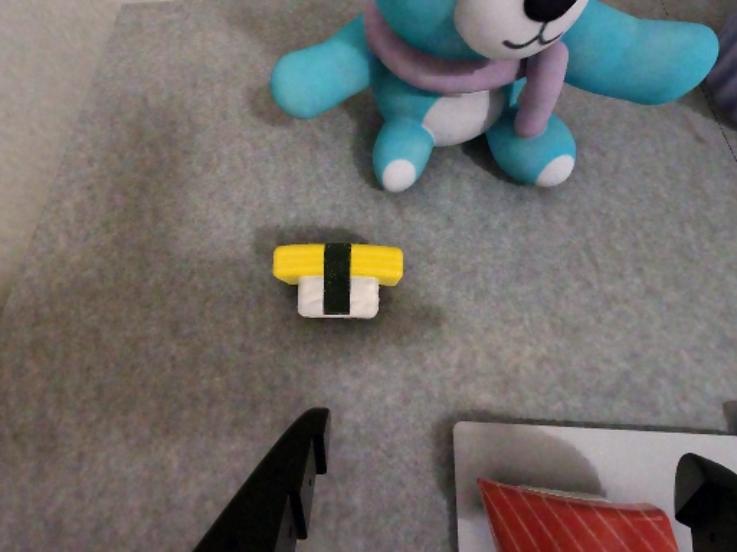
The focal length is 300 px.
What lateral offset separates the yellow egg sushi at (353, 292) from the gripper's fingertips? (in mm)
13 to the left
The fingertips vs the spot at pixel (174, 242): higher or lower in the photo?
lower
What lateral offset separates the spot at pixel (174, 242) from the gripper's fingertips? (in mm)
90 to the left
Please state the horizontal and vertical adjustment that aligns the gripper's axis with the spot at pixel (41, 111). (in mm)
173 to the left / 64 up
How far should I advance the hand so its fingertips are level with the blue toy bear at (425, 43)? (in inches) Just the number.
2.3
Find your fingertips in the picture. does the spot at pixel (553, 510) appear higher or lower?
lower
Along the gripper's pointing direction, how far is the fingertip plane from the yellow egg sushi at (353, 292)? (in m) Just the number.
0.038
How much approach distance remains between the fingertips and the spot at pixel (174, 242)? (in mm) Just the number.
74
